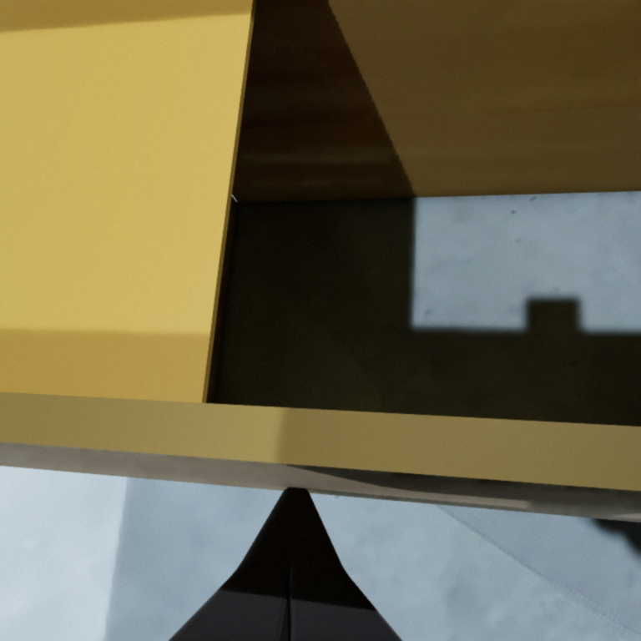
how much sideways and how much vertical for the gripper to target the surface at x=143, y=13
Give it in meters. Left: 0.070 m, up: 0.108 m.
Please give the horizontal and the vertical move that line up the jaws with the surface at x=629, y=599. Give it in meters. Right: 0.246 m, down: 0.283 m.
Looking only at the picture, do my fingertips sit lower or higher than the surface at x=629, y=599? Higher.
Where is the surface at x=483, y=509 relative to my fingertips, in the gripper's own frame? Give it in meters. Right: 0.145 m, down: 0.246 m, forward: 0.261 m.
